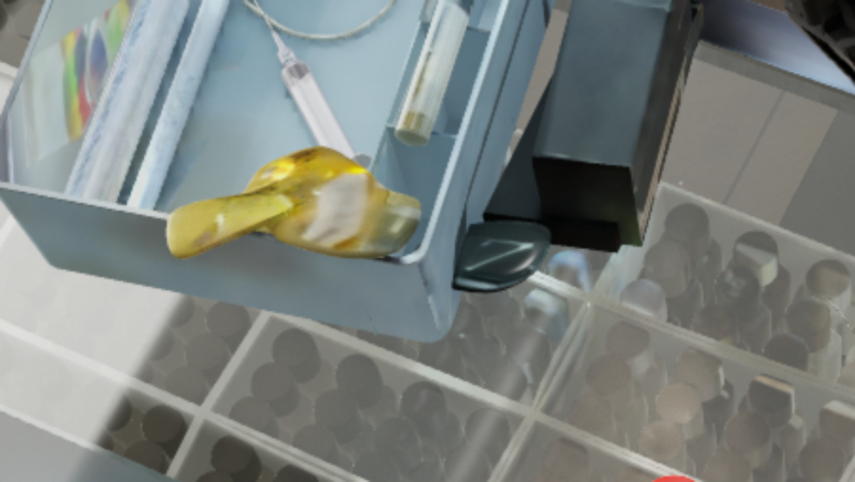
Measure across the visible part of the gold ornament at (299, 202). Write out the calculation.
True size ≈ 11.9 cm
Opposite edges: (189, 203), (418, 201)
Apparent size = sqrt((418 - 189)^2 + (203 - 201)^2) = 229 px
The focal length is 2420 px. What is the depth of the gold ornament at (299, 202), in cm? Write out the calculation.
Distance = focal length * true size / apparent size = 2420 * 11.9 / 229 = 125.8 cm
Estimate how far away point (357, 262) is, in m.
1.232
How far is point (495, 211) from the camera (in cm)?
130.5
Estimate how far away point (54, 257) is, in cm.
135.3
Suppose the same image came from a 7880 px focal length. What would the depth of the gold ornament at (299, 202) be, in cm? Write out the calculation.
Distance = focal length * true size / apparent size = 7880 * 11.9 / 229 = 409.5 cm
